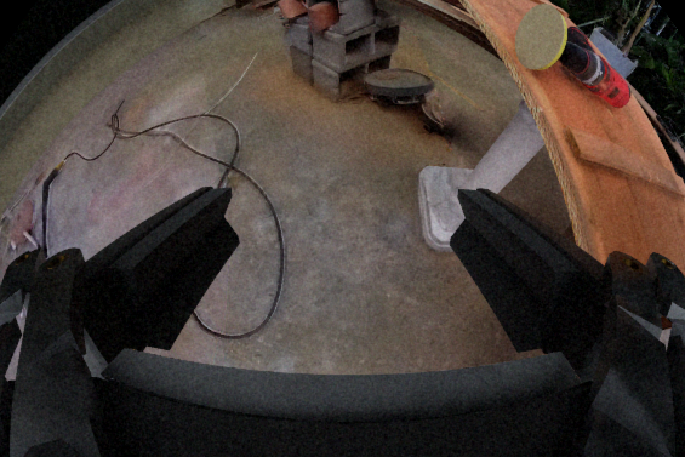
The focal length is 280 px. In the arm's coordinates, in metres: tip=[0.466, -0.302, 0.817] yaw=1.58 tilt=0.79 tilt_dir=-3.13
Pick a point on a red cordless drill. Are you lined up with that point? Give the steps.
Red cordless drill: pixel (572, 47)
Going straight down, the gripper lands at: (345, 319)
Error right in the image ≈ 0.277 m
Error up in the image ≈ 0.249 m
Image right, in the arm's axes = (cos(yaw), sin(yaw)) = (cos(1.58), sin(1.58)) = (-0.009, 1.000)
Image up, in the arm's axes = (-sin(yaw), cos(yaw)) = (-1.000, -0.009)
Move = error right · image right + error up · image up = 0.277 · (-0.009, 1.000) + 0.249 · (-1.000, -0.009) = (-0.251, 0.275) m
Target = tip + move = (0.466, -0.302) + (-0.251, 0.275) = (0.215, -0.027) m
Distance to move = √((-0.251)² + 0.275²) = 0.372 m
Lined up (within 0.02 m)? 0.372 ≥ 0.02, so no
